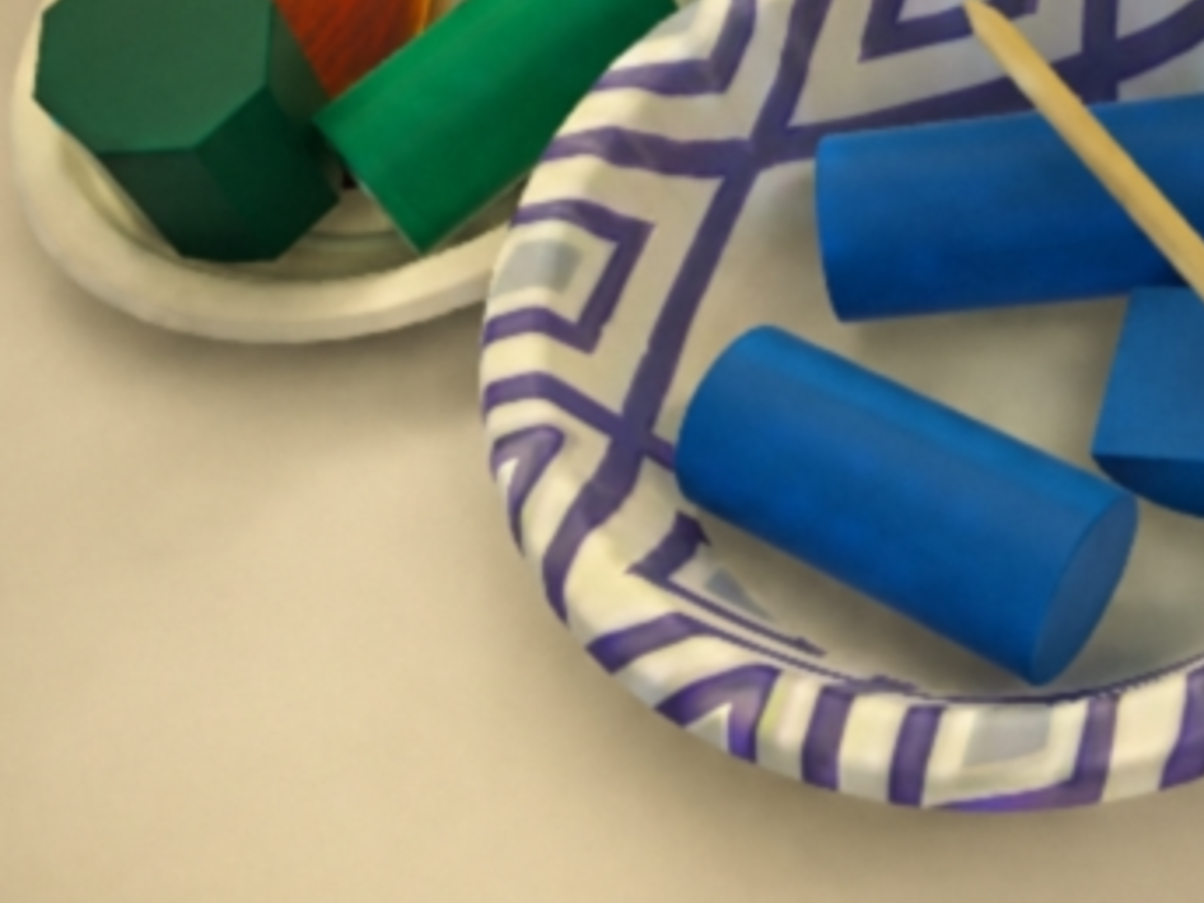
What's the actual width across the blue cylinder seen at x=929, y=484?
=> 0.029 m.
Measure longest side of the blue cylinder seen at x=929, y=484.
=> 0.065 m.
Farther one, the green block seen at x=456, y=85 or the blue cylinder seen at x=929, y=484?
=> The green block.
